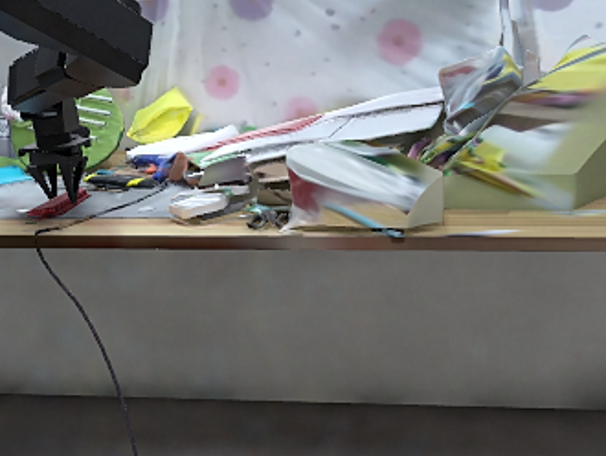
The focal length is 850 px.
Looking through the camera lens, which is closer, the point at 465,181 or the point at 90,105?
the point at 465,181

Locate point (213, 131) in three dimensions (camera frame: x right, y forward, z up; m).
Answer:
(-0.192, 1.816, 0.209)

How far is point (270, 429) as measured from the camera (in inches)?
81.85

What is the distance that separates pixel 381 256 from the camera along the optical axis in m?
2.051

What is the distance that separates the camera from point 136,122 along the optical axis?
1.742 m

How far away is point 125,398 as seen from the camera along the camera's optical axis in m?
2.258

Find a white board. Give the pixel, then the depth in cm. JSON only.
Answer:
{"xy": [404, 100], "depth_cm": 156.4}

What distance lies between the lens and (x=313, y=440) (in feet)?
6.641

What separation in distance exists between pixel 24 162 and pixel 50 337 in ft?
2.430

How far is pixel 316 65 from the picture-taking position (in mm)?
1753

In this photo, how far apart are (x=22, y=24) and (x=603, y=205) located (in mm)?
887

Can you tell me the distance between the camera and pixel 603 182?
133.4cm

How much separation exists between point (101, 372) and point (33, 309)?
9.40 inches

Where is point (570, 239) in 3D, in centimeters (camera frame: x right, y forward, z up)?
(37.2, 117.4, -1.6)

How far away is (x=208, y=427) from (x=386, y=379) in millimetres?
452

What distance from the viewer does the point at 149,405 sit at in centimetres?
221.6

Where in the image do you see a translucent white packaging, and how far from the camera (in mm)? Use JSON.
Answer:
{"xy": [329, 186], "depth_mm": 1219}
